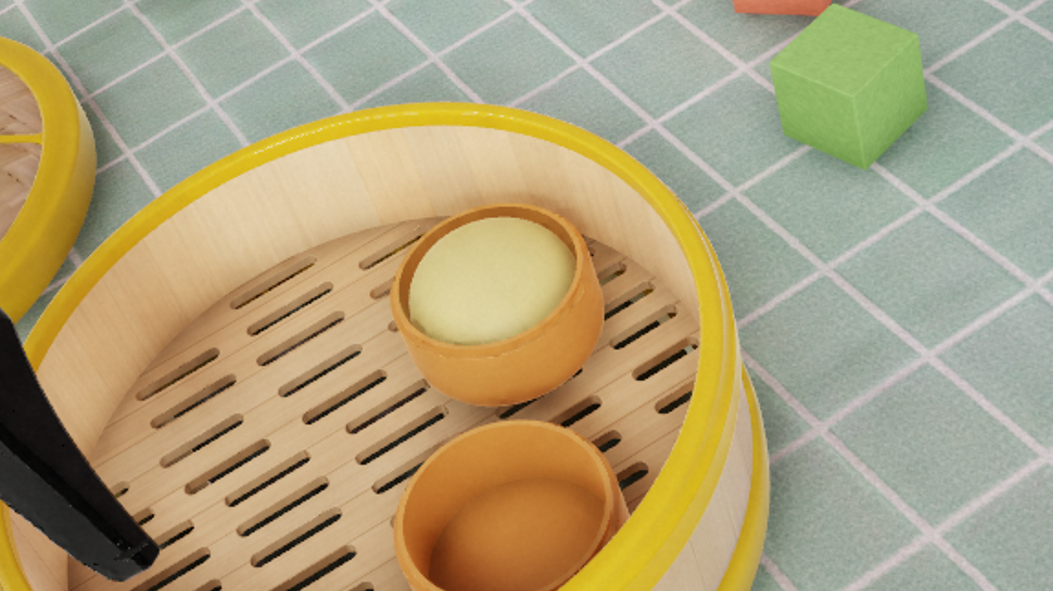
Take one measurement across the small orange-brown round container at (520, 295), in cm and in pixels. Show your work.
True size ≈ 5.9 cm
Edge pixels: (405, 342), (592, 267)
Size in the image = sqrt((592 - 405)^2 + (342 - 267)^2) = 201 px
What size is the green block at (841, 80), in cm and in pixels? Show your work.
True size ≈ 5.2 cm
Edge pixels: (778, 53), (921, 115)
Size in the image = sqrt((921 - 778)^2 + (115 - 53)^2) = 156 px
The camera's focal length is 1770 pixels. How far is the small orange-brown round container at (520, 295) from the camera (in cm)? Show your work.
Depth = focal length * true size / size in the image = 1770 * 5.9 / 201 = 52.0 cm
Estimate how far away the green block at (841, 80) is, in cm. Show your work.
Depth = focal length * true size / size in the image = 1770 * 5.2 / 156 = 59.0 cm
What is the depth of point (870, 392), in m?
0.513
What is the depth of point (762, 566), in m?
0.484
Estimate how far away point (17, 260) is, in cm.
64.7
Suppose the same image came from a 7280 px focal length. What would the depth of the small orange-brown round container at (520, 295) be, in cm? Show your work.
Depth = focal length * true size / size in the image = 7280 * 5.9 / 201 = 213.7 cm
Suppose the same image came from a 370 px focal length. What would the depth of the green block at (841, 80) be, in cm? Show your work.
Depth = focal length * true size / size in the image = 370 * 5.2 / 156 = 12.3 cm
